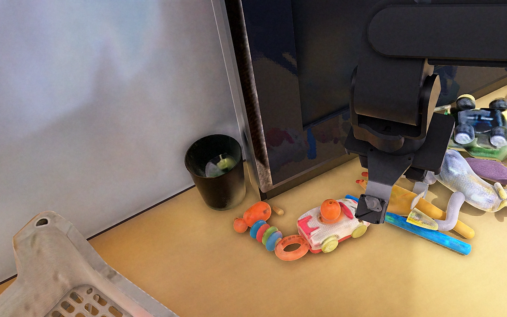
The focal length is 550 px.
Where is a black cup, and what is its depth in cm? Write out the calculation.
Position in the image: (195, 159)
Edge pixels: (203, 137), (237, 205)
Apparent size = sqrt((237 - 203)**2 + (205 - 137)**2) = 76 px
Physical size ~ 11.1 cm
Distance from the camera = focal length * physical size / apparent size = 550 * 11.1 / 76 = 80.3 cm
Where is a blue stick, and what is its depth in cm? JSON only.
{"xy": [402, 220], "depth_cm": 73.3}
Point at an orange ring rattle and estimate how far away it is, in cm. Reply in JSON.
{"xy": [250, 218], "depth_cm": 75.5}
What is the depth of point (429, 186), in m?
0.781
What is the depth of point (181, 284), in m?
0.729
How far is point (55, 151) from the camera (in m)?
0.677
